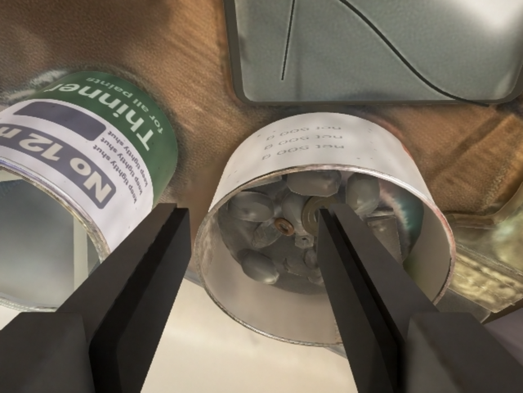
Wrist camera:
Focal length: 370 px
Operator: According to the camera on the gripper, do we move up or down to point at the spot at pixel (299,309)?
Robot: Down
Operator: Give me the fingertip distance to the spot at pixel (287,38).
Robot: 15.0 centimeters
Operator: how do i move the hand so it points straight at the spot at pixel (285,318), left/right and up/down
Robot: Right by 2.1 centimeters; down by 13.8 centimeters
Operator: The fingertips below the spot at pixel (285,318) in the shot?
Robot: No
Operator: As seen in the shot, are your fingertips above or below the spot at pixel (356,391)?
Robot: Above
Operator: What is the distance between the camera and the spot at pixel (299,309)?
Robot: 28.2 centimeters
